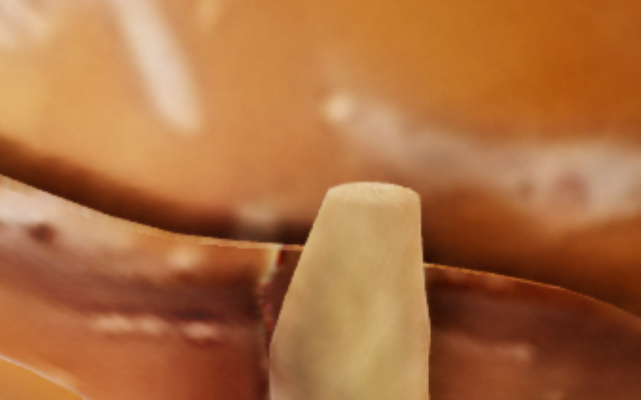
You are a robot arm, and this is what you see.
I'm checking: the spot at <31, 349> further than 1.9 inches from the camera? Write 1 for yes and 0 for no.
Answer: 1
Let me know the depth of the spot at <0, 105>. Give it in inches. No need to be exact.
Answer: approximately 4 inches
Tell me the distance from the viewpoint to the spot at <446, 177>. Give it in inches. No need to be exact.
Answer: approximately 4 inches
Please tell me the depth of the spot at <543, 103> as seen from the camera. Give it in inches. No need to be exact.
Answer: approximately 4 inches
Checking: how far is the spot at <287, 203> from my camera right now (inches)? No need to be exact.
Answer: approximately 4 inches
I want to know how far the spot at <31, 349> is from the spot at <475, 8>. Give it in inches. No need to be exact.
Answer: approximately 2 inches
